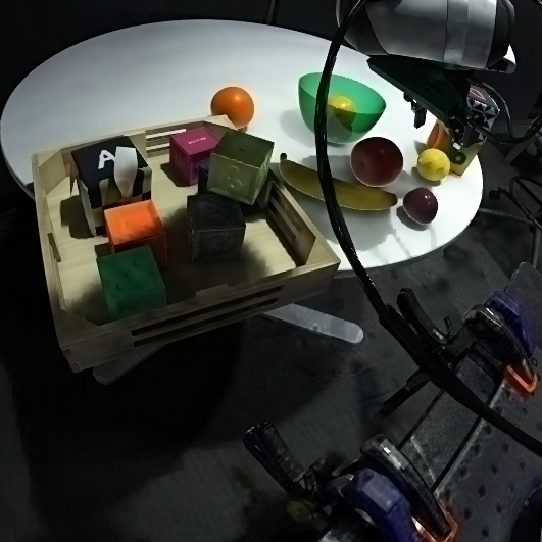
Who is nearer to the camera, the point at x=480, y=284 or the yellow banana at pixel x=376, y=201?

the yellow banana at pixel x=376, y=201

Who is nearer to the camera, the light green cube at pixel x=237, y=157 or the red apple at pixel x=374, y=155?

the light green cube

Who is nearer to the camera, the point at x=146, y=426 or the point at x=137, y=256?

the point at x=137, y=256

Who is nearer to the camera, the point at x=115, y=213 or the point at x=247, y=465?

the point at x=115, y=213

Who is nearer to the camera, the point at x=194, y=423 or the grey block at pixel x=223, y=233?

the grey block at pixel x=223, y=233

